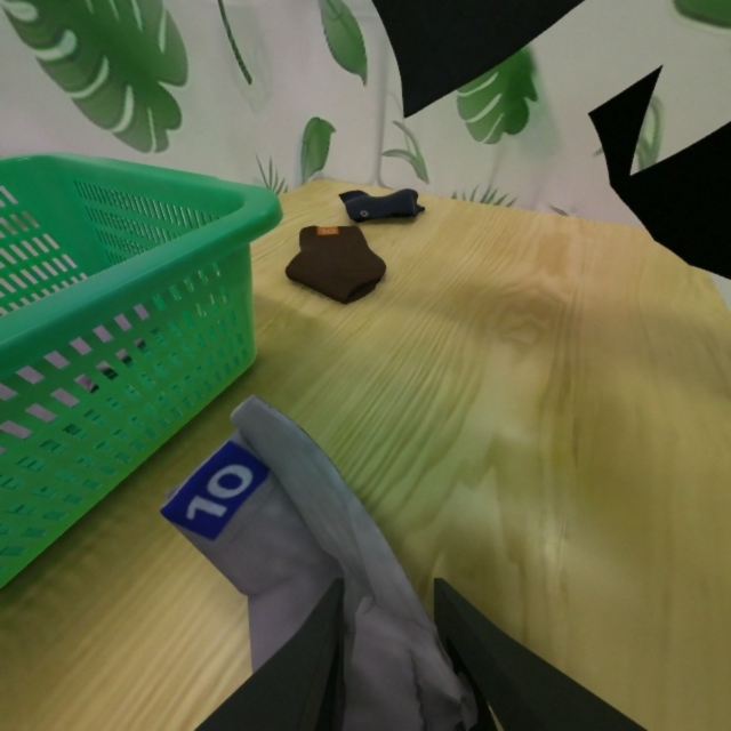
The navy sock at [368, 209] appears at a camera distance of 39.0 centimetres.
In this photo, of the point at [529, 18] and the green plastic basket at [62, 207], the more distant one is the green plastic basket at [62, 207].
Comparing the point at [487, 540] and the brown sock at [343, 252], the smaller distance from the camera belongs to the point at [487, 540].
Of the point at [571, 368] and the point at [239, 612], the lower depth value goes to the point at [239, 612].
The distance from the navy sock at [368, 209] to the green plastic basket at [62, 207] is 31.8 centimetres.
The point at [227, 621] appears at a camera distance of 11.4 centimetres.
